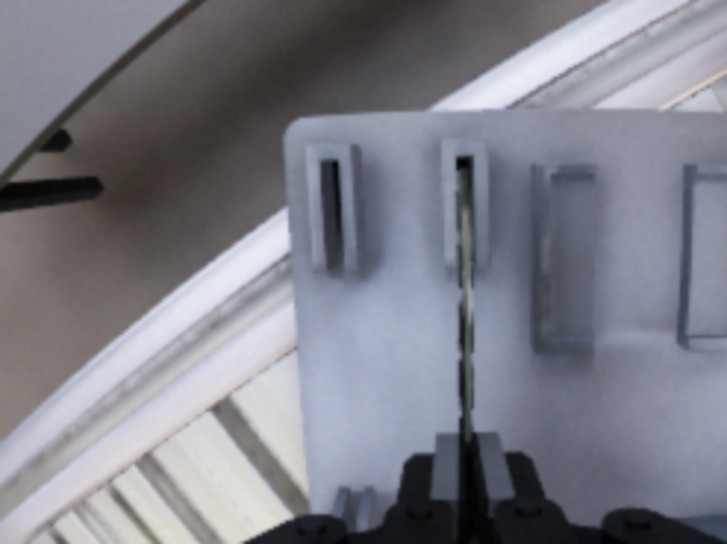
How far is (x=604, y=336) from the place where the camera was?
199 mm

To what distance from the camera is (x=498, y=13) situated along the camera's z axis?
81.3 centimetres

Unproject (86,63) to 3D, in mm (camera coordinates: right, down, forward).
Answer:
(-231, -181, 515)

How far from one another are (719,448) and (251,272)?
16.9 centimetres

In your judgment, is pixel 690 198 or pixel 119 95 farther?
pixel 119 95

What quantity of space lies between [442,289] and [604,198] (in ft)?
0.19

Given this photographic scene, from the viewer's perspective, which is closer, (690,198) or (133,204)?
(690,198)

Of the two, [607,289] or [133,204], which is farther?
[133,204]

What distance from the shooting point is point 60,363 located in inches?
37.56

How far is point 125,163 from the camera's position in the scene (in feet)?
2.94

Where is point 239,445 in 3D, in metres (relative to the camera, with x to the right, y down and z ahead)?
(-0.044, 0.060, 0.226)

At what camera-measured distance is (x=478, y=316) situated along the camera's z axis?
203mm

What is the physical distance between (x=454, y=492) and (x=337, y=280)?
10.0cm

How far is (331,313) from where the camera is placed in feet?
0.68

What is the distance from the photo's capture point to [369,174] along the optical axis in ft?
0.66

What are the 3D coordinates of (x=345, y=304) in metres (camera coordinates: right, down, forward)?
(-0.005, 0.010, 0.207)

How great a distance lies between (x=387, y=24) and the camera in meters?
0.83

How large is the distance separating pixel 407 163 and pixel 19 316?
936mm

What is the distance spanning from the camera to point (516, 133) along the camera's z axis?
0.19 metres

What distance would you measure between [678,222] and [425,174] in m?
0.08
